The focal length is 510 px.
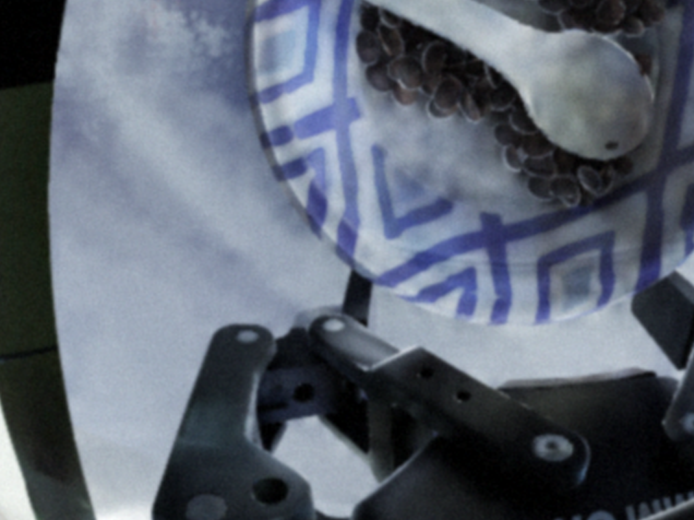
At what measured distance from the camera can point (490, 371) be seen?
0.608 feet

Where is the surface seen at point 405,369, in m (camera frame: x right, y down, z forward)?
(0.010, 0.020, 0.090)

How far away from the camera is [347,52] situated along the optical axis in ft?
0.451

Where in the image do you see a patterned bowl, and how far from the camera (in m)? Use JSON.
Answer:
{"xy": [456, 238], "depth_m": 0.145}

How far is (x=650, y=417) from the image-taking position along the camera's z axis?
78 millimetres

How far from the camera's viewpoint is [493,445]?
0.233 feet

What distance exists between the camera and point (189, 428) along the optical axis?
0.268ft

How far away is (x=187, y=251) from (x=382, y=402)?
0.111 m

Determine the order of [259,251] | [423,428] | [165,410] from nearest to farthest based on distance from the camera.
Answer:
[423,428] → [259,251] → [165,410]

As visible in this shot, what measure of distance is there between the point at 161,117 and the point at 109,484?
0.199 metres

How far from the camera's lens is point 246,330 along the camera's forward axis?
11.1cm

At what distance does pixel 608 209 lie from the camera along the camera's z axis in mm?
141

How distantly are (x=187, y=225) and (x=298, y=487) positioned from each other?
0.124 meters

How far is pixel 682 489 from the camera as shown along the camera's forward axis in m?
0.061

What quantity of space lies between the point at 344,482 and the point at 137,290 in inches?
4.69

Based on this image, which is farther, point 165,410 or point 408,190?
point 165,410

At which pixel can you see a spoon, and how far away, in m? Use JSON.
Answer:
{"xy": [598, 94], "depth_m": 0.135}

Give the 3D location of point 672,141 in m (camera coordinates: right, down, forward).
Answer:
(0.100, -0.034, 0.130)
